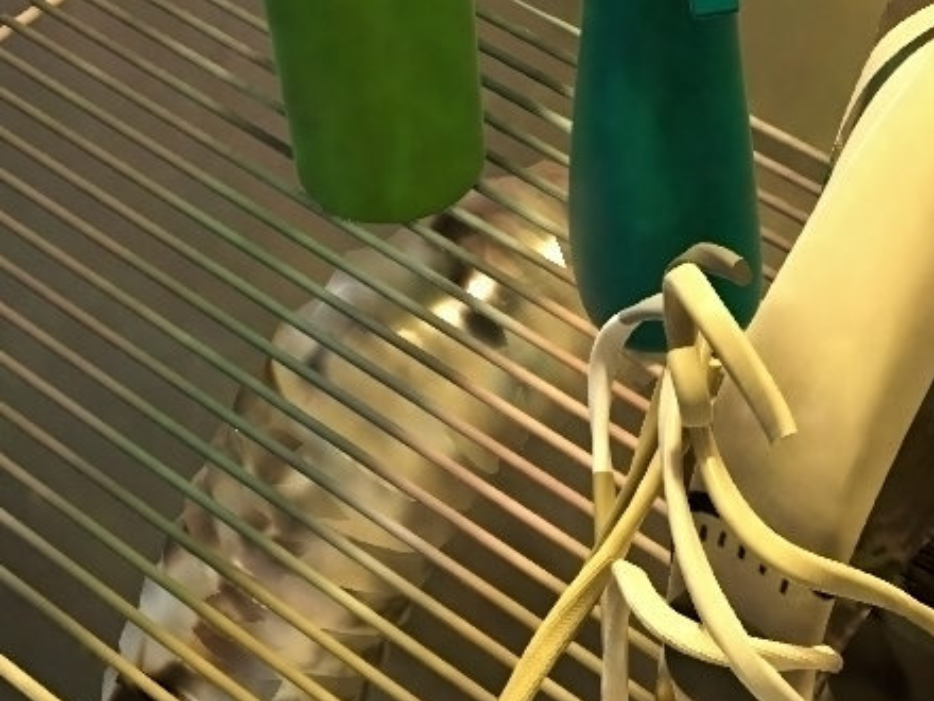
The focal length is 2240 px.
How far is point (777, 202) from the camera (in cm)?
72.2
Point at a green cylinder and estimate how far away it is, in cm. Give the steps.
Pixel: (355, 83)
Edges: (275, 72), (479, 56)
Size in pixels = sqrt((479 - 275)^2 + (72 - 56)^2) = 205 px
Physical size: about 6.3 cm
Depth = focal length * physical size / size in pixels = 2240 * 6.3 / 205 = 68.8 cm
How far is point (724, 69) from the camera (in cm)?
61.8
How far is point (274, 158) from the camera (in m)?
0.98
